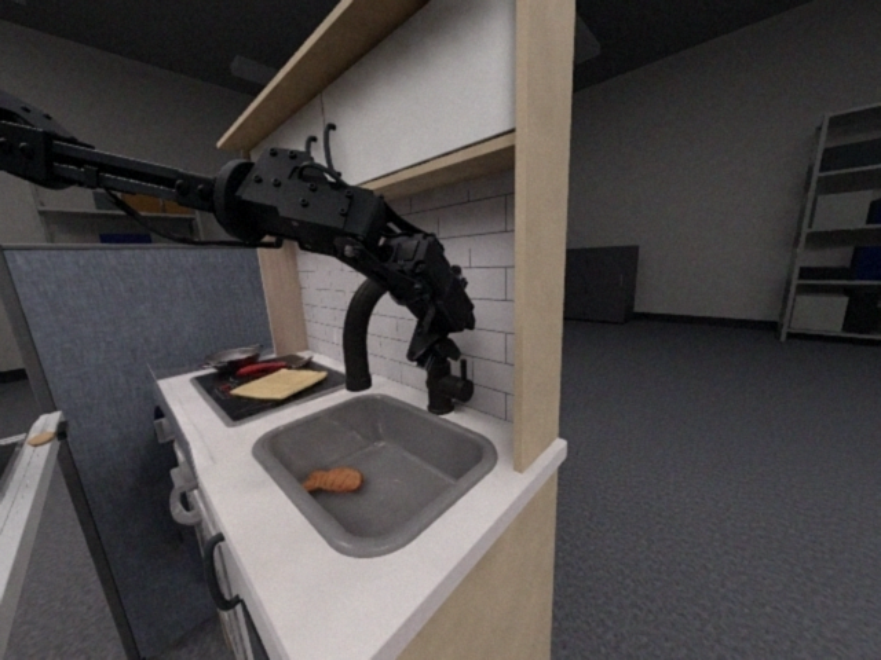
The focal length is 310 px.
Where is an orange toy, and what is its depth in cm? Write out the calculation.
Pixel: (339, 484)
Endpoints: (308, 479), (363, 479)
Size in pixels = 363 - 308 = 55 px
Actual size ≈ 6.8 cm
Distance = focal length × actual size / size in pixels = 310 × 6.8 / 55 = 38.3 cm
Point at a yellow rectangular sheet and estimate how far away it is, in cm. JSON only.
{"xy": [284, 387], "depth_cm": 50.2}
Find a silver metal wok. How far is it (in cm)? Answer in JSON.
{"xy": [225, 362], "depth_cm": 58.2}
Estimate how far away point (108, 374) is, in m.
0.60
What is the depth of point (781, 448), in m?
1.31
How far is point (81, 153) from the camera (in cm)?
19.4
